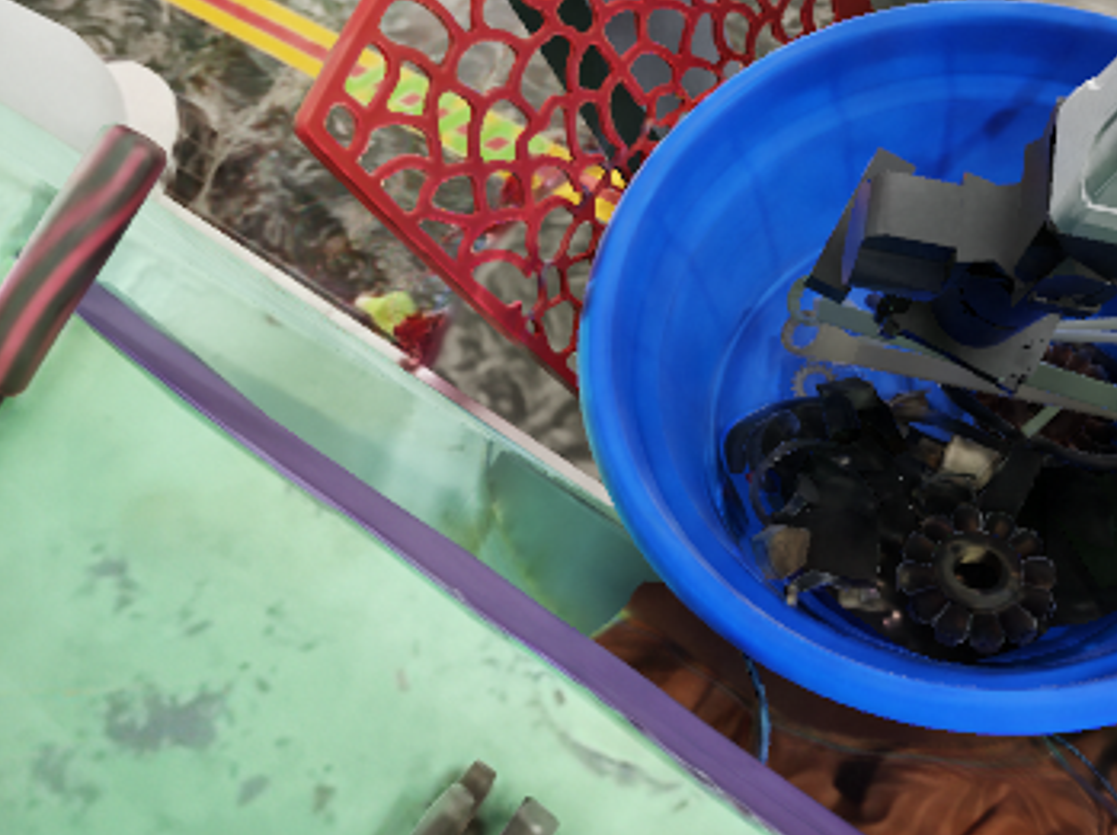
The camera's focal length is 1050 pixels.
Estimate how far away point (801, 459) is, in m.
0.78
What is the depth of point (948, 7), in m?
0.73
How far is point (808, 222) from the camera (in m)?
0.86
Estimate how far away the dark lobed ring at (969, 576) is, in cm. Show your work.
Real size ≈ 9.3 cm
Opposite edges: (903, 563), (1052, 592)
Apparent size = √((1052 - 903)² + (592 - 563)²) = 152 px
Depth = focal length × real size / apparent size = 1050 × 9.3 / 152 = 64.2 cm
